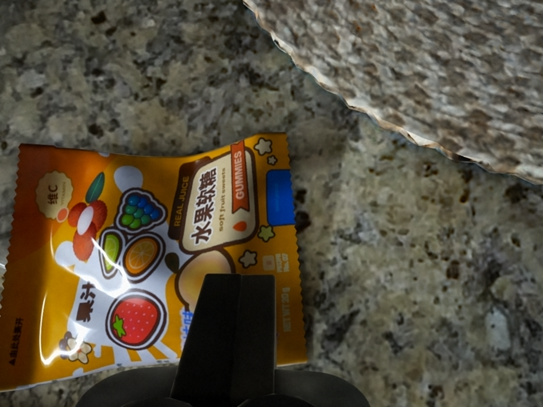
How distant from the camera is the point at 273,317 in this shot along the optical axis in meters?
0.071

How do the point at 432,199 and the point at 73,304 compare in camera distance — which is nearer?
the point at 73,304

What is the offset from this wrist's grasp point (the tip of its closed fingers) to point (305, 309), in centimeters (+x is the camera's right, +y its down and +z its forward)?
(1.9, 1.9, 8.8)

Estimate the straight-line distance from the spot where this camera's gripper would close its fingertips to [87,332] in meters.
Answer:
0.095

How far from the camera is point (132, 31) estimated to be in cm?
22.2

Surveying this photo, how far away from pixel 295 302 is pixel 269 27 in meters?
0.129

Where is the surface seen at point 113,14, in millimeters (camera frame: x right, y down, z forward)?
(-78, -94, 226)

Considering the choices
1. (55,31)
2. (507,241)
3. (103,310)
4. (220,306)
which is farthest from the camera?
(55,31)

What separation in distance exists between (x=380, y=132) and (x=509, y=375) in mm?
109

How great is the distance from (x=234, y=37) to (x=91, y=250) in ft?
0.396

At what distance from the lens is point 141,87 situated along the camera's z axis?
0.212 metres

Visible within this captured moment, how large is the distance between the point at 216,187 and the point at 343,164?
0.057 m

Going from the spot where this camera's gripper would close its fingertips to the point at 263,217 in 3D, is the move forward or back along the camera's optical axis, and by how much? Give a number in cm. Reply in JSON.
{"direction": "forward", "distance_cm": 8.3}

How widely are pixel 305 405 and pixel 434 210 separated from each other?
0.159m

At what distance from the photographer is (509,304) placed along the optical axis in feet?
0.584

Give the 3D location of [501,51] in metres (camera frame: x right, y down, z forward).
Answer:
(0.106, -0.070, 0.211)

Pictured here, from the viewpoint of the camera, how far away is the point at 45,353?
165 millimetres

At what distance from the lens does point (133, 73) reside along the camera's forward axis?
0.704ft

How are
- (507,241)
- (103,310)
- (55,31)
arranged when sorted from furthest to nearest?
(55,31) → (507,241) → (103,310)

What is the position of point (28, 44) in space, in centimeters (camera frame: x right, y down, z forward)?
(-11.7, -7.6, 22.0)

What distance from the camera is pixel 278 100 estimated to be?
20.9 centimetres

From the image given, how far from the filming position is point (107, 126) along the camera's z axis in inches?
8.09

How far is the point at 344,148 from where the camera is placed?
0.659 feet

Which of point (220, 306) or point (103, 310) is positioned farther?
point (103, 310)

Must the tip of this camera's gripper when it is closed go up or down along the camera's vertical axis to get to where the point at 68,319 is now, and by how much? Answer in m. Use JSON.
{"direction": "down", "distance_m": 0.019}

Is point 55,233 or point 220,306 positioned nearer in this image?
point 220,306
